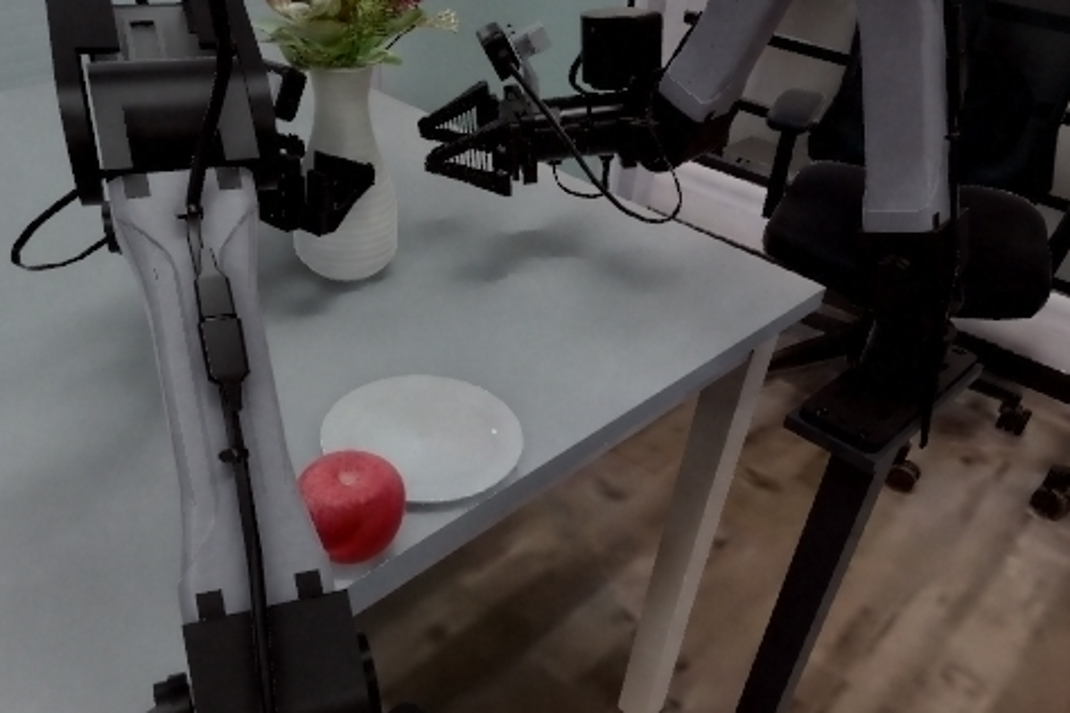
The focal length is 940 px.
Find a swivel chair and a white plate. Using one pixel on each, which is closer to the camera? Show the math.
Swivel chair: pixel (1050, 497), depth: about 181.8 cm
White plate: pixel (457, 425), depth: about 74.4 cm
Compare the depths: 74.4 < 181.8
Answer: white plate
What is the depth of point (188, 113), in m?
0.41
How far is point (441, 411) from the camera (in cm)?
75.7
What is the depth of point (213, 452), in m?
0.39
